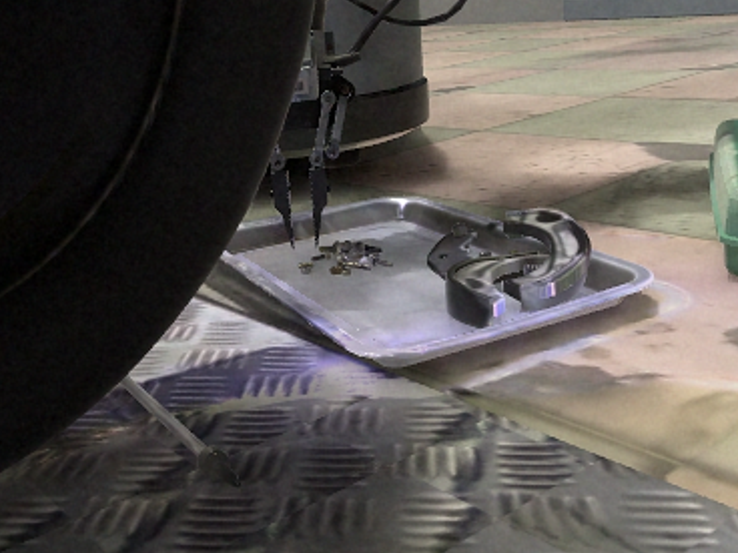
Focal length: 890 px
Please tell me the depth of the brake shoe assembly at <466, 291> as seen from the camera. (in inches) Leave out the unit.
21.7
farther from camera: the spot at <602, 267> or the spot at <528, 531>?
spot at <602, 267>
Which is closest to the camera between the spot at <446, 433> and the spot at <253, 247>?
spot at <446, 433>
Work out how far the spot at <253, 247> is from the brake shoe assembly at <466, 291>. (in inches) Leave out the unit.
9.9
